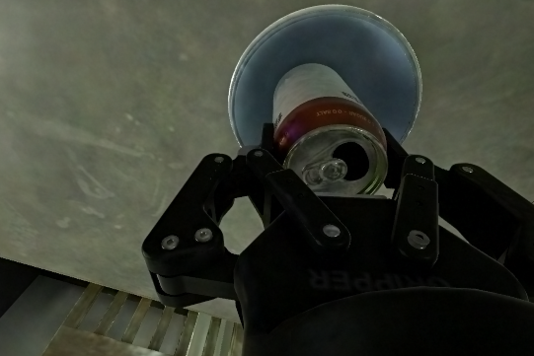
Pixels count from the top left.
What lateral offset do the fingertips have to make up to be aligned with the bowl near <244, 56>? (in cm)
5.6 cm to the left
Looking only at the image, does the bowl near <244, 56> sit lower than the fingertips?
no
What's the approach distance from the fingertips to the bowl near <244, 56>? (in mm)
about 43 mm
